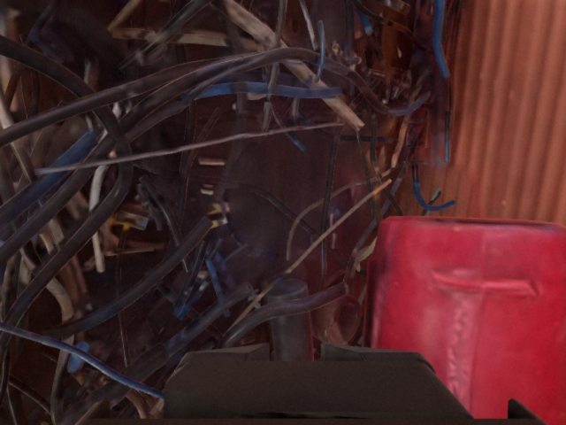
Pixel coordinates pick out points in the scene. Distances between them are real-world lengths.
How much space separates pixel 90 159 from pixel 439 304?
128 mm

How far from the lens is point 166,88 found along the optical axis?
0.292ft

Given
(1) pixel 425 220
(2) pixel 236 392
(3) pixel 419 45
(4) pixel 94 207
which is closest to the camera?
(2) pixel 236 392

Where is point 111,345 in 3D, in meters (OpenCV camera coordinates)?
(-0.069, 0.053, 0.131)

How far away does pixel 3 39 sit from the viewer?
0.211 feet

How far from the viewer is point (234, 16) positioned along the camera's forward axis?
0.115 meters

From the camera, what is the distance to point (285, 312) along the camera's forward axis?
5.62 inches

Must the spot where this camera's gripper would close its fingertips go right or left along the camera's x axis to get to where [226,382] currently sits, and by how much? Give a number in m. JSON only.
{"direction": "left", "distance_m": 0.020}

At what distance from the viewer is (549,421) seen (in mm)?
124

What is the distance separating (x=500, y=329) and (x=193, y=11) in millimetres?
156

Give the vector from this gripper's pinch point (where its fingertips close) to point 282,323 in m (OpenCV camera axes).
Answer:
(-0.006, -0.013, 0.009)

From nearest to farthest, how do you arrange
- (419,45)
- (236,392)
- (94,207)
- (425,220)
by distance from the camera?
(236,392) → (94,207) → (425,220) → (419,45)

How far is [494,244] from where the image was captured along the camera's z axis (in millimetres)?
122

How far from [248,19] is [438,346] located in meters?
0.144

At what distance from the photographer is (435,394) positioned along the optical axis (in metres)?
0.073

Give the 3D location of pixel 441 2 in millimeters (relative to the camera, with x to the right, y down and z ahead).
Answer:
(81, -107, 165)

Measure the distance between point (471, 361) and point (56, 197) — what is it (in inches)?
5.93

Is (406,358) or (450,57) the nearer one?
(406,358)

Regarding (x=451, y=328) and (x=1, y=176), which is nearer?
(x=1, y=176)

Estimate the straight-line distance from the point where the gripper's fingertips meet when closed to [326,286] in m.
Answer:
0.060

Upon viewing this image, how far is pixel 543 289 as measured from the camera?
4.62 inches

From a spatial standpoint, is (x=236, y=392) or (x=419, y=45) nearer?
(x=236, y=392)

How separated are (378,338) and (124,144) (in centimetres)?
12.8

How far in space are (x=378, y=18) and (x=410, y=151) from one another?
0.300 feet

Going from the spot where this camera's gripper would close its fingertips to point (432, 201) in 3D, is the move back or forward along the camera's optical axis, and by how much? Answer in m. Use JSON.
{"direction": "forward", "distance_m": 0.081}

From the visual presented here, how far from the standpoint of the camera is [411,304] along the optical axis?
0.132 meters

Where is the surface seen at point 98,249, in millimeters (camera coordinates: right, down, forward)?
(-66, 13, 117)
